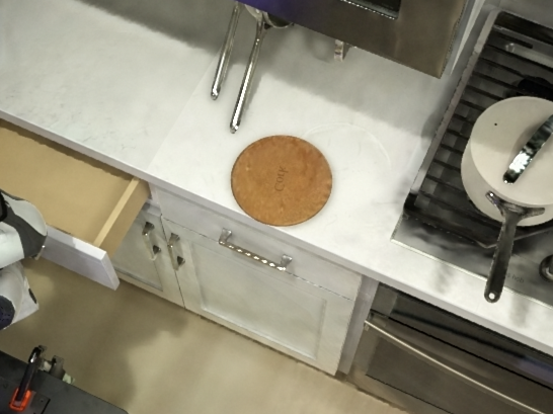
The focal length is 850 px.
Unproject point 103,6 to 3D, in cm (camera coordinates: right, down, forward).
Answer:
(-34.7, -40.3, 171.7)

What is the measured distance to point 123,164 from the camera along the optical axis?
1.569 m

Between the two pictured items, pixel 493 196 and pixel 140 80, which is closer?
pixel 493 196

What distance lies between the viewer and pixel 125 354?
93.09 inches

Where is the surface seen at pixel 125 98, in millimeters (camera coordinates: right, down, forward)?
(-288, -206, 1622)

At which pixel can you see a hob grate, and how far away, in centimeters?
(469, 71), 160.1 centimeters

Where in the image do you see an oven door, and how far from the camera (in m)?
[396, 353], 1.824 m

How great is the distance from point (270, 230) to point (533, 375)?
1.870 ft

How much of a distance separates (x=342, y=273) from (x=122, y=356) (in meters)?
0.987

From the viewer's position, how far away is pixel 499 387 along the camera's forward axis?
1718 mm

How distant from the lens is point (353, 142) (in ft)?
5.201

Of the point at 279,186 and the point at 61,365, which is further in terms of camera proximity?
the point at 61,365

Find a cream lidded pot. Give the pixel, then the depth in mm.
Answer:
[487,194], 1381 mm

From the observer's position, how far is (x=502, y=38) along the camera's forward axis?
1.687m

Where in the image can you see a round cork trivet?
(262, 181)

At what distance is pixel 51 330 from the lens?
7.853ft

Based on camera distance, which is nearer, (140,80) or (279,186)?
(279,186)

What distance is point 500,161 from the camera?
4.538ft

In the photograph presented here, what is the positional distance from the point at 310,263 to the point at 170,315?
2.924ft

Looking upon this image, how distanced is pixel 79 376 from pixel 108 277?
80.0cm

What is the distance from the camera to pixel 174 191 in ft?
5.153
